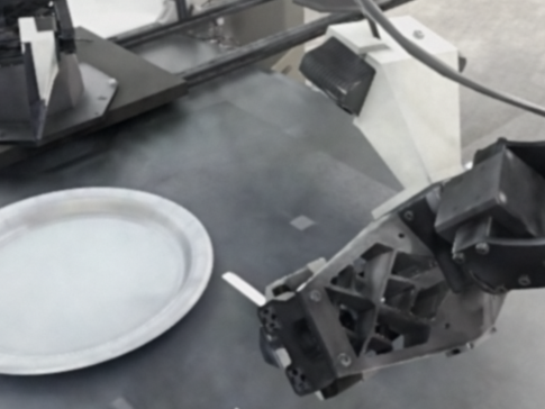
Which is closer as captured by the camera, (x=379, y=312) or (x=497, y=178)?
(x=497, y=178)

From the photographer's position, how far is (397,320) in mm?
325

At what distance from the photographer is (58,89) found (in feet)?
2.869

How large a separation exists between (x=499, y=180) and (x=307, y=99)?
719mm

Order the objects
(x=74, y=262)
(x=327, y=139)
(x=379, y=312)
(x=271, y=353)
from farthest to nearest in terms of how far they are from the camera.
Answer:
(x=327, y=139) > (x=74, y=262) > (x=271, y=353) > (x=379, y=312)

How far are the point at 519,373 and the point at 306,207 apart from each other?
0.958 ft

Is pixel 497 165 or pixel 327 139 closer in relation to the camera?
pixel 497 165

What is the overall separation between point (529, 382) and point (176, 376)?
0.281 m

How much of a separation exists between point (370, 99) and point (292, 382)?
12.9 centimetres

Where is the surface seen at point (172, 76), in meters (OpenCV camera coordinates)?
(-0.128, -0.163, 0.975)

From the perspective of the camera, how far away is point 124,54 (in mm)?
1040

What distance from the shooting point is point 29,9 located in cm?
63.3

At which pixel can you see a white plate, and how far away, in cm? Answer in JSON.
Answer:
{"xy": [24, 279], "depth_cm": 70.4}

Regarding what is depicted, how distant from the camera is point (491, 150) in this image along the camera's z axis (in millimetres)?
308

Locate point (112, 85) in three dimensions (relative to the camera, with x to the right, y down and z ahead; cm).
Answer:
(-19.8, -14.7, 94.4)

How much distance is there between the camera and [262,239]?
73.9 cm

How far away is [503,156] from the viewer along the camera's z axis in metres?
0.289

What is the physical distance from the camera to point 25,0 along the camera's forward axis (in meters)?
0.612
